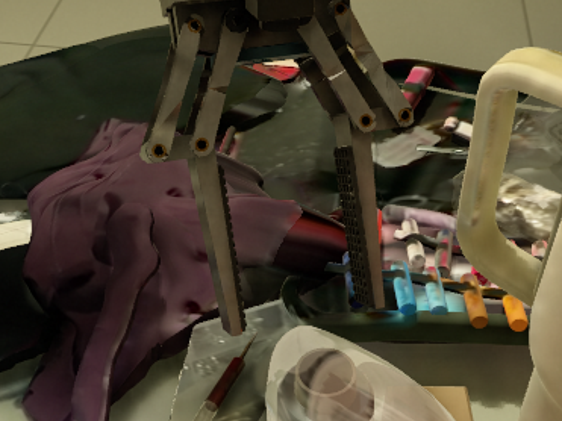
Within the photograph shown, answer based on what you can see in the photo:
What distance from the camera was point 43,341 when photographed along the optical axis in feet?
1.86

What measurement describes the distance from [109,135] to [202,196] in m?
0.32

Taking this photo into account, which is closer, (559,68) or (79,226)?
(559,68)

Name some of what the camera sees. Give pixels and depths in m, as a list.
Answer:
- light blue cylinder (433, 285): 0.568 m

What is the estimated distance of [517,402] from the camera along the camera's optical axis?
0.57 metres

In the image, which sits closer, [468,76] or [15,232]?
[15,232]

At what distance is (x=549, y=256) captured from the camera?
43.9 centimetres

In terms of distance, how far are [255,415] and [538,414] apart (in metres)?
0.15

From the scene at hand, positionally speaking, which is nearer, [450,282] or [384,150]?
[450,282]

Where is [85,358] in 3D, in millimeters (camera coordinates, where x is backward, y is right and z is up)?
(-539, -113, -85)

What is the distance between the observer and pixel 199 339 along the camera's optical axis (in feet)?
1.85

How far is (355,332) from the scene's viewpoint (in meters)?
0.56

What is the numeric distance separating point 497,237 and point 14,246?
33.6cm

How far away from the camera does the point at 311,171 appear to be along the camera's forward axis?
710mm

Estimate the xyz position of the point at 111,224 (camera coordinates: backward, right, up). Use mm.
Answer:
(-566, -103, -9)

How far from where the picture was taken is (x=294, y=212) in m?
0.60

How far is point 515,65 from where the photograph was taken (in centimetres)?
41.2

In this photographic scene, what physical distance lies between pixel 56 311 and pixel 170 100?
0.793ft
